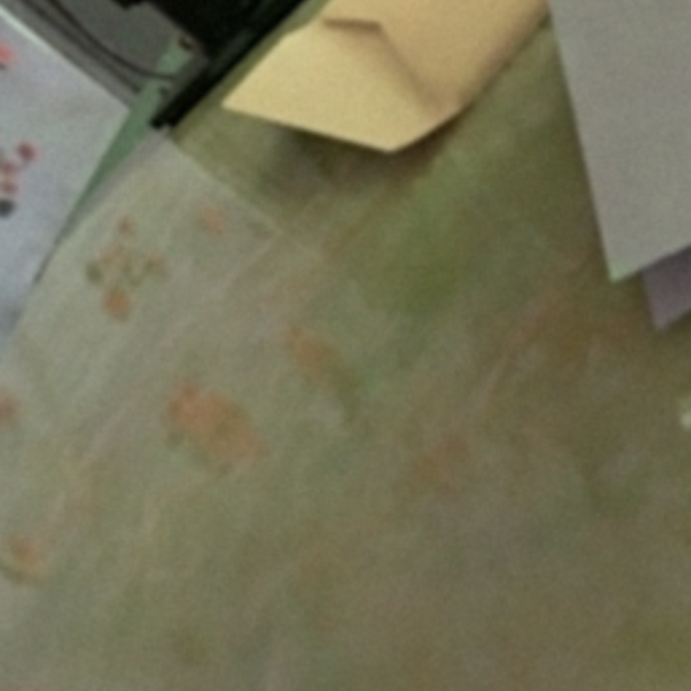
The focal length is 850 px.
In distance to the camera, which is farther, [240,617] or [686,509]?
[240,617]

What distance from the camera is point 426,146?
231 mm

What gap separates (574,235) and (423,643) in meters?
0.081

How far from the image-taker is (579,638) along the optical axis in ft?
0.363

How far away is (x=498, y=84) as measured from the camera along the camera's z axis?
21.6cm

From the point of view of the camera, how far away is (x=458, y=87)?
0.226m

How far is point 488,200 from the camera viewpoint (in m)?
0.190

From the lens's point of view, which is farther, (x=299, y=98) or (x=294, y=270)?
(x=299, y=98)

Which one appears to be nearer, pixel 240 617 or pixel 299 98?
pixel 240 617

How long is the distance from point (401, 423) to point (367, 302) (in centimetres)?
4.7

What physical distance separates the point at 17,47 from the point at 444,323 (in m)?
0.802

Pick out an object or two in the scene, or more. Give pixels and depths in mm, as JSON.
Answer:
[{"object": "brown envelope", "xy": [423, 47], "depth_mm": 260}]

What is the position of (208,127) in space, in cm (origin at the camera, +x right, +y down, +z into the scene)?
(-8.1, -12.4, 47.6)

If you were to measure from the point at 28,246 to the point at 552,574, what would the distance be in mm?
711

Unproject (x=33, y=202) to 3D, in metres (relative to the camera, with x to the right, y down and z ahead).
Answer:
(-0.299, -0.124, 0.765)

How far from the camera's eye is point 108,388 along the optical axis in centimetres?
34.5

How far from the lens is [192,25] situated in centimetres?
51.4

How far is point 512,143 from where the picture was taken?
19.4cm
